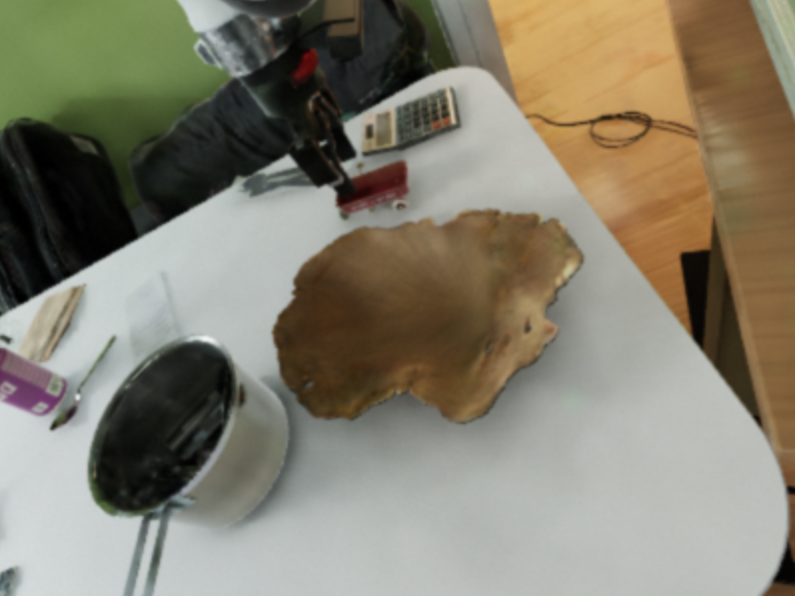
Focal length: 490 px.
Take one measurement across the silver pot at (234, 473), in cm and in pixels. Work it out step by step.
Real size ≈ 15.3 cm
Edge pixels: (96, 430), (212, 529)
Size in the image = √((212 − 96)² + (529 − 430)²) = 153 px
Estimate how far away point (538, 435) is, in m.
0.40
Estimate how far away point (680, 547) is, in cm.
32.1
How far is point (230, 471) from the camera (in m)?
0.44
